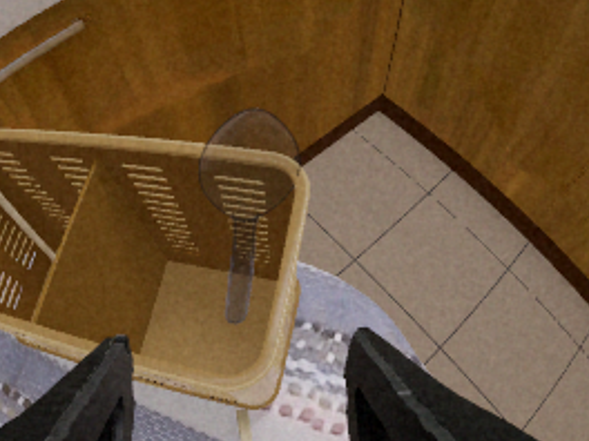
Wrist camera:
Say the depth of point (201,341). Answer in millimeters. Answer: 282 millimeters
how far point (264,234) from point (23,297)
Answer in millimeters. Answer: 186 millimeters
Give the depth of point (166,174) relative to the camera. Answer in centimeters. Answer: 20 centimeters
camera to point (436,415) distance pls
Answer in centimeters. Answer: 6 centimeters
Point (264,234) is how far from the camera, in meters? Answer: 0.24 meters
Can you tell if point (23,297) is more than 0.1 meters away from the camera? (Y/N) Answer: Y
